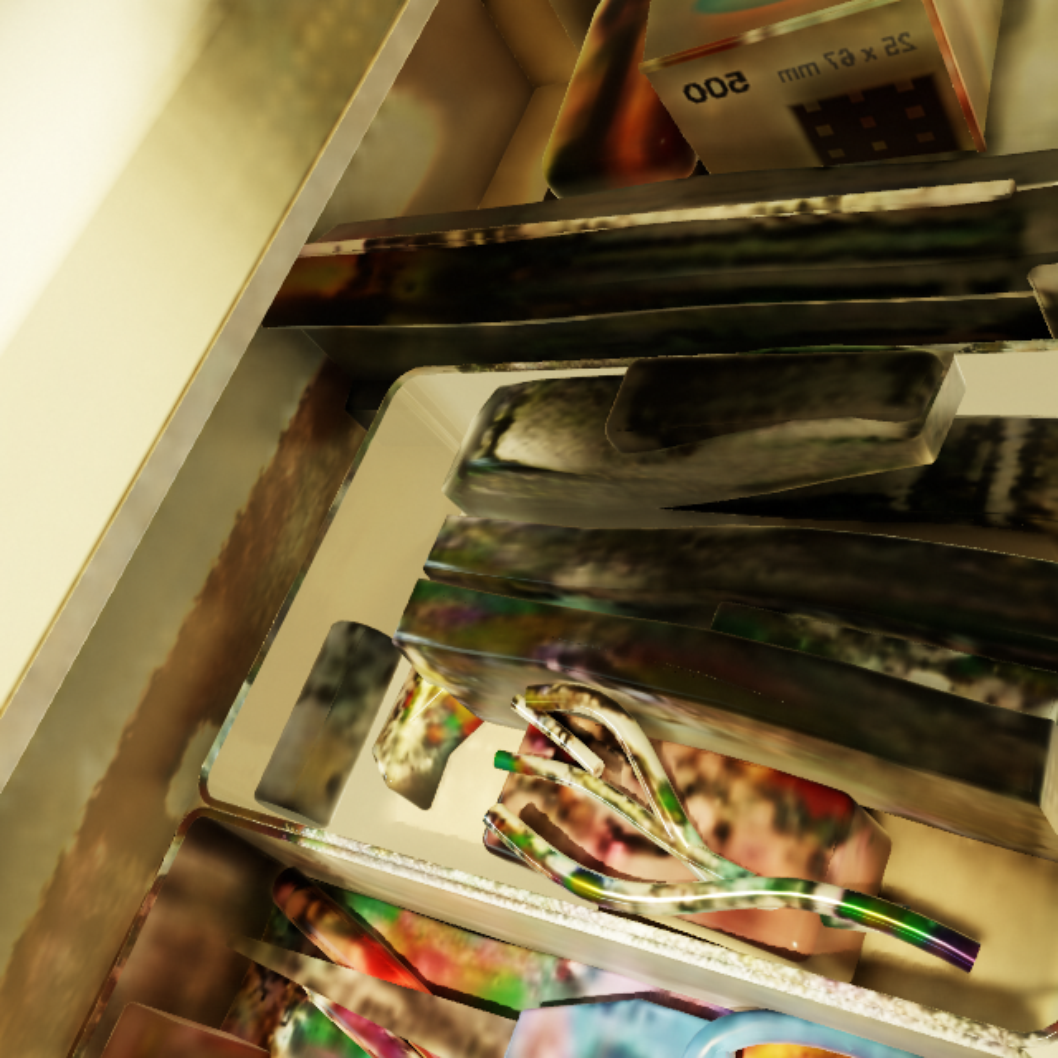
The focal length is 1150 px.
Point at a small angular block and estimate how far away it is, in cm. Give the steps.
Location: (404, 752)
Endpoints: (389, 788), (448, 692)
Size in pixels = sqrt((448 - 389)^2 + (788 - 692)^2) = 113 px
Actual size ≈ 3.2 cm
Distance = focal length * actual size / size in pixels = 1150 * 3.2 / 113 = 32.6 cm
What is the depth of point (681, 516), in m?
0.319
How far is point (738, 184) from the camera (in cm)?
32.9
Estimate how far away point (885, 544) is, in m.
0.260
